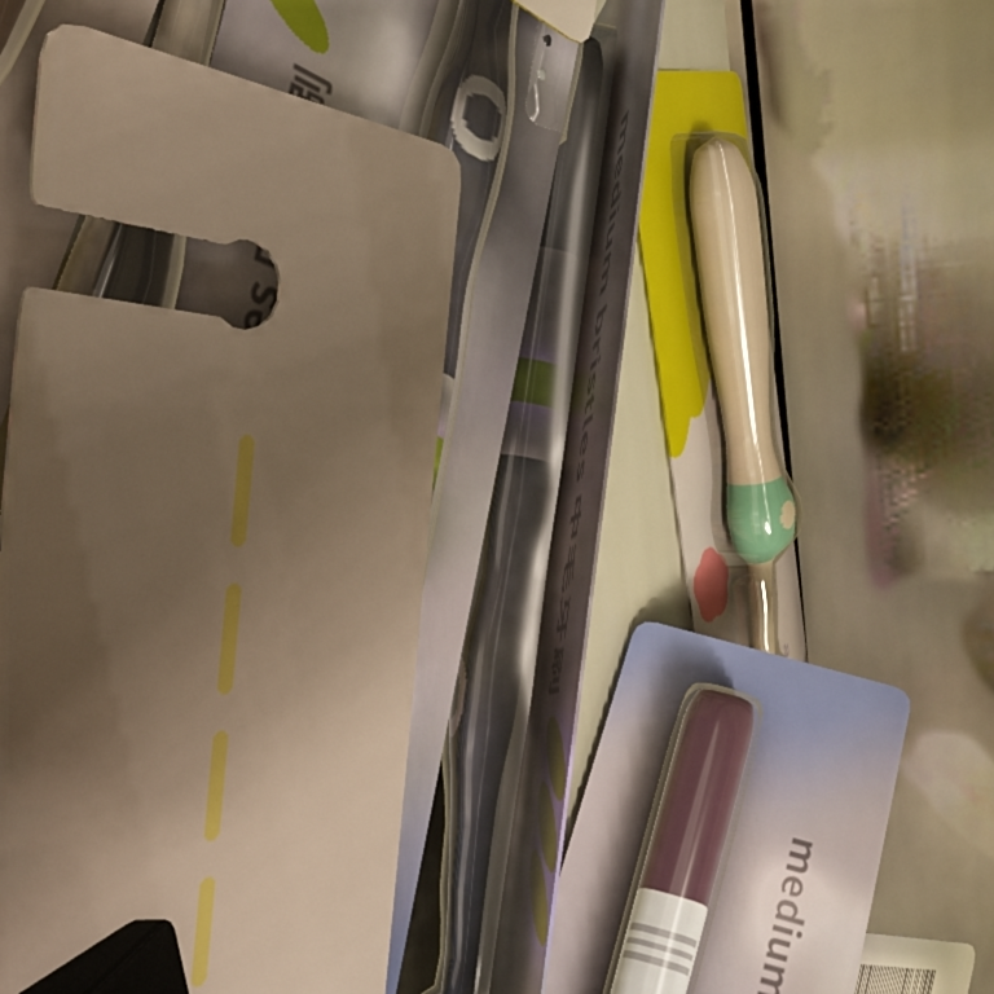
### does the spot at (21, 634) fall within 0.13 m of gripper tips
yes

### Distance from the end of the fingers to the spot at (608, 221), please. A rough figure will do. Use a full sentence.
Distance from the claw tips to the spot at (608, 221) is estimated at 0.13 m.

